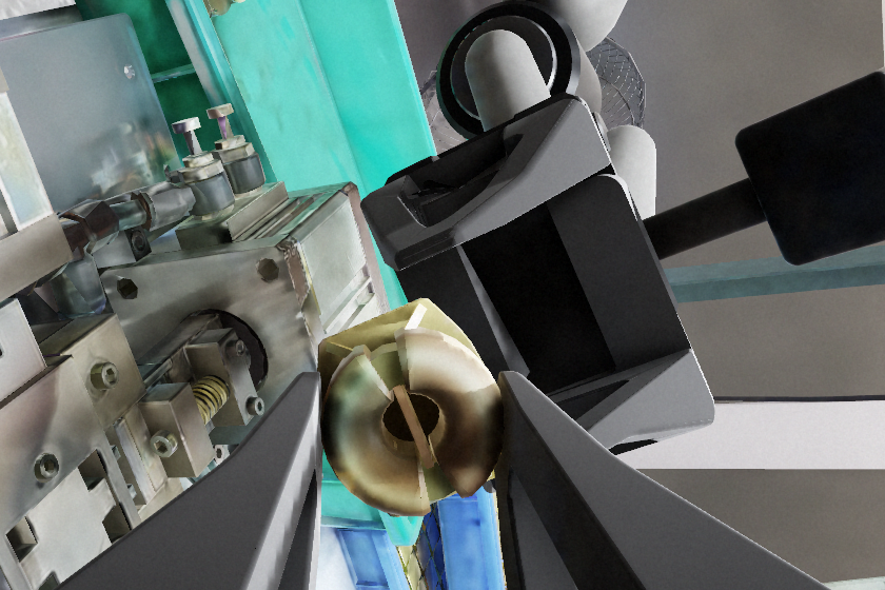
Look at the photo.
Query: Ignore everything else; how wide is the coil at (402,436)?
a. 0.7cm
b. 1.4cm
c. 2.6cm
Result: c
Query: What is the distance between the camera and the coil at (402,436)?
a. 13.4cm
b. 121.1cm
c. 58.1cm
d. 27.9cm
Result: a
